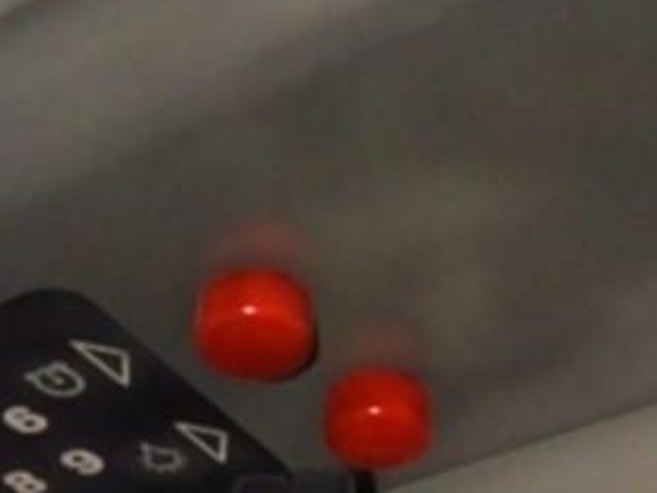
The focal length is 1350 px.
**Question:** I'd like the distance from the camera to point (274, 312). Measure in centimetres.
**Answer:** 16 cm

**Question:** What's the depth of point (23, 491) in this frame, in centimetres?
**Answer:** 21 cm

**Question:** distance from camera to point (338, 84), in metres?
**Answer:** 0.14 m

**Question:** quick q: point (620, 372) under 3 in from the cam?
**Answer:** nope

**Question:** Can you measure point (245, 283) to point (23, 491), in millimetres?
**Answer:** 64 mm

